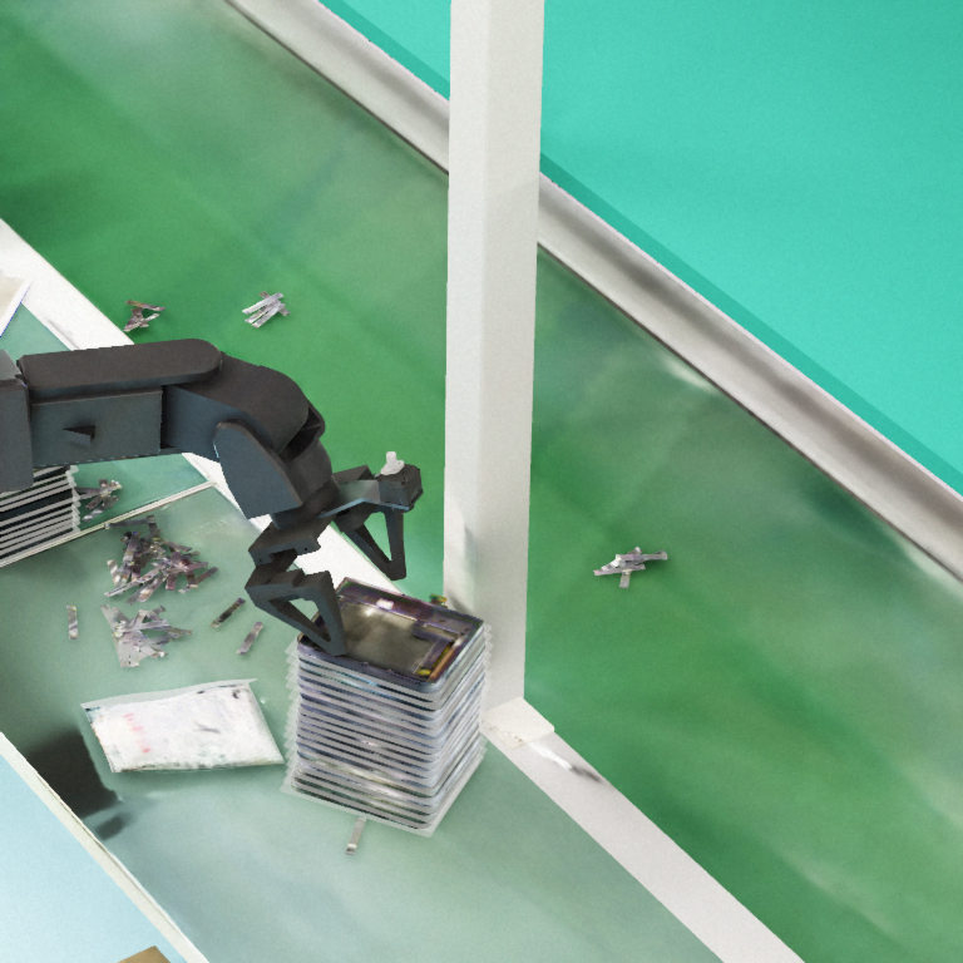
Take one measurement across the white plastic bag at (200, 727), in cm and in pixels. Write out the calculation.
True size: about 13.4 cm
Opposite edges: (97, 737), (265, 721)
Size in the image = sqrt((265 - 97)^2 + (737 - 721)^2) = 169 px
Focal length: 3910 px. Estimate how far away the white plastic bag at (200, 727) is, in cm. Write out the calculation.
Depth = focal length * true size / size in the image = 3910 * 13.4 / 169 = 310.0 cm
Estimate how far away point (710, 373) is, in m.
3.541
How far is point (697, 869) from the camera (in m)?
3.023
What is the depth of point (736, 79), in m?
2.960
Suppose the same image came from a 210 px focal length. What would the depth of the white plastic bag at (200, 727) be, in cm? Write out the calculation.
Depth = focal length * true size / size in the image = 210 * 13.4 / 169 = 16.7 cm
